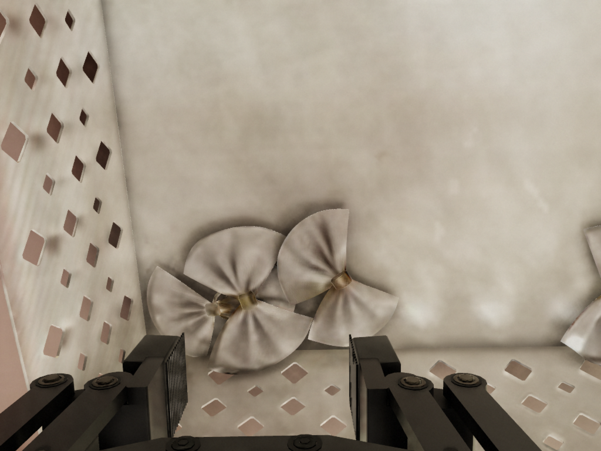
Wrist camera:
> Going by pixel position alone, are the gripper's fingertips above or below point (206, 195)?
The gripper's fingertips appear below point (206, 195) in the photo.
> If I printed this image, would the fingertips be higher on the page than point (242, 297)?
No.
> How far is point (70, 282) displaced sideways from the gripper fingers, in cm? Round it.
Something like 5 centimeters to the left.
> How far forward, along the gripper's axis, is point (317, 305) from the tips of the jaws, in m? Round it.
Around 0.05 meters forward.
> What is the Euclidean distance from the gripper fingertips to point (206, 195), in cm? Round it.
6 centimeters away.
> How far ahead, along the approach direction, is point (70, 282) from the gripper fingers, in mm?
About 12 millimeters, forward only.
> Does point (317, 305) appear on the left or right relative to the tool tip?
The answer is right.
